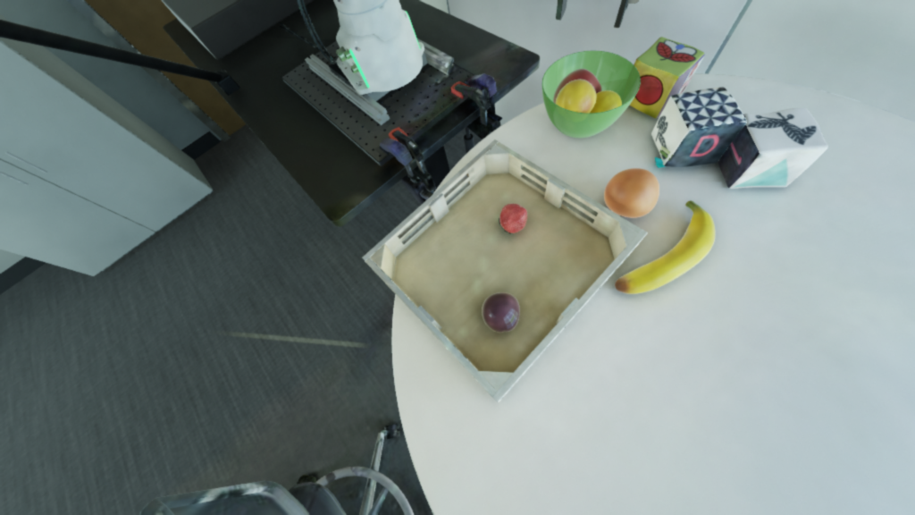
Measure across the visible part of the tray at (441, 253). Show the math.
Real size ≈ 29.9 cm
Edge pixels: (430, 330), (562, 181)
Apparent size = √((562 - 430)² + (330 - 181)²) = 199 px
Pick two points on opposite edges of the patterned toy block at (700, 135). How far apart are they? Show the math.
Real size ≈ 11.4 cm
Edge pixels: (694, 91), (704, 164)
Apparent size = √((704 - 694)² + (164 - 91)²) = 74 px
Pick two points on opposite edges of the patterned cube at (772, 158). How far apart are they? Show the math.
Real size ≈ 10.9 cm
Edge pixels: (768, 113), (776, 186)
Apparent size = √((776 - 768)² + (186 - 113)²) = 73 px
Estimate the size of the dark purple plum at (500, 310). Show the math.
Real size ≈ 5.3 cm
Edge pixels: (500, 292), (500, 332)
Apparent size = 332 - 292 = 40 px
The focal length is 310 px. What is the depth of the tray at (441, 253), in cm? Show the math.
Depth = focal length × real size / apparent size = 310 × 29.9 / 199 = 46.6 cm
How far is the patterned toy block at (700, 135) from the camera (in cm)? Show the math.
Depth = focal length × real size / apparent size = 310 × 11.4 / 74 = 47.8 cm
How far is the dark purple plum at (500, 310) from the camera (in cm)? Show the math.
Depth = focal length × real size / apparent size = 310 × 5.3 / 40 = 41.1 cm
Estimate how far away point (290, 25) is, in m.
0.947
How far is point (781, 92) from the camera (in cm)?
54.1
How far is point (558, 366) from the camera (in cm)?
41.5
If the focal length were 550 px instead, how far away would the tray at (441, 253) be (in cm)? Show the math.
Depth = focal length × real size / apparent size = 550 × 29.9 / 199 = 82.6 cm
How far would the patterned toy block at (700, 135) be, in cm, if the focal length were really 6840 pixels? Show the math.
Depth = focal length × real size / apparent size = 6840 × 11.4 / 74 = 1053.7 cm
